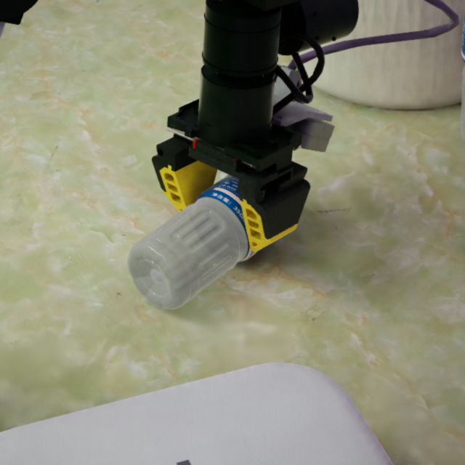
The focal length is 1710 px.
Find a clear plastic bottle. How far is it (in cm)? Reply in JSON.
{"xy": [208, 235], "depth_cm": 132.7}
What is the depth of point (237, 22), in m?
1.258
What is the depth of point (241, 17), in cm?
125.7
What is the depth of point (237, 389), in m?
1.135
